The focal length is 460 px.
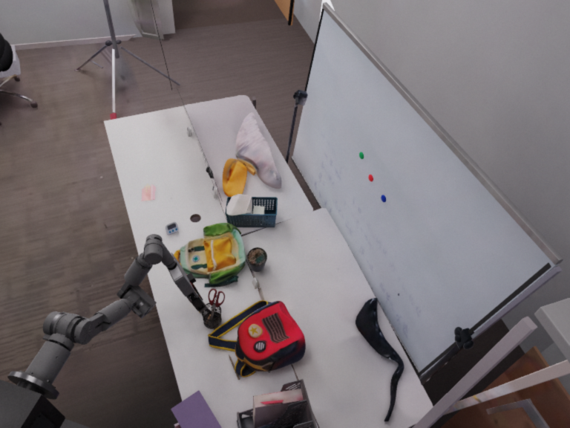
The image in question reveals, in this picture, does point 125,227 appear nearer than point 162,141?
No

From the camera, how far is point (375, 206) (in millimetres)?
2140

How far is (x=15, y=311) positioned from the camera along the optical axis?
2.933m

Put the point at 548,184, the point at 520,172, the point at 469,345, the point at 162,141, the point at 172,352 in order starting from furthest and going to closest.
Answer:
the point at 162,141, the point at 520,172, the point at 548,184, the point at 172,352, the point at 469,345

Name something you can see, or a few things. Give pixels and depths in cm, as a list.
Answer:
- blue plastic basket [270, 219]: 251.7 cm
- pale bag [248, 142]: 286.7 cm
- black strap [364, 316]: 224.4 cm
- yellow green small backpack [222, 244]: 242.8 cm

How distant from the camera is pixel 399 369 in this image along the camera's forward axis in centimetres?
209.1

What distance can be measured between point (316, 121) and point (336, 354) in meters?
1.215

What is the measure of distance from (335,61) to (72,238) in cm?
229.9

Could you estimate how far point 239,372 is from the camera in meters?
2.029

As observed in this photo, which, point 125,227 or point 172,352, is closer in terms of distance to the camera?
point 172,352

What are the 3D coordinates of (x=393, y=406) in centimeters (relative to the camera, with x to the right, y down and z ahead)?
(47.2, 83.3, 199.8)

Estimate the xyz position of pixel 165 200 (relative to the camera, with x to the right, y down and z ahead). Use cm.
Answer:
(-69.4, -7.9, 266.6)

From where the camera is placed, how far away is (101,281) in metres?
3.108

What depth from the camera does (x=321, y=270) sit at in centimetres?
242.7

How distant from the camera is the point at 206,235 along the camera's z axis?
2.477m

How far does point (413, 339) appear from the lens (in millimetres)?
2129

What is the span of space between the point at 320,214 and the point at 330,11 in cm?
110.0

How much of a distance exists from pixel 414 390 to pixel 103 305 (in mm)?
2006
